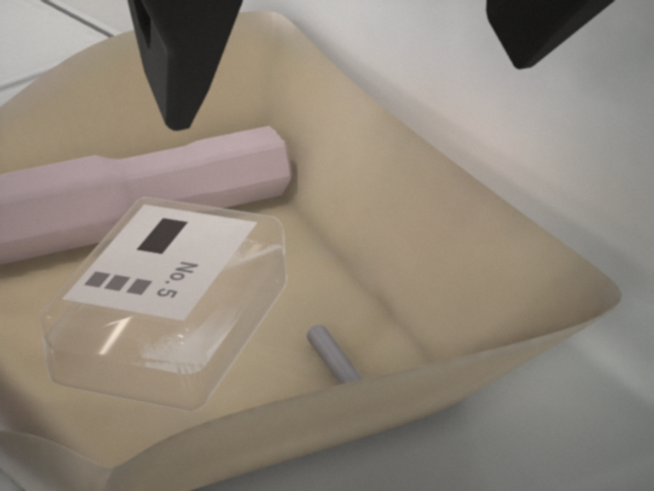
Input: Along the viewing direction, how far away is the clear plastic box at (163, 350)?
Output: 0.373 meters
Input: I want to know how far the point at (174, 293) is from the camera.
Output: 0.384 meters
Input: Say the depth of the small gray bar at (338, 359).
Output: 0.395 meters
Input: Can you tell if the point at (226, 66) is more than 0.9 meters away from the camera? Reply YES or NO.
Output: NO
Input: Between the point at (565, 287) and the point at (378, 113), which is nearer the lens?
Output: the point at (565, 287)
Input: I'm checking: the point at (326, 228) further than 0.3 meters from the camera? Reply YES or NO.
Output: YES
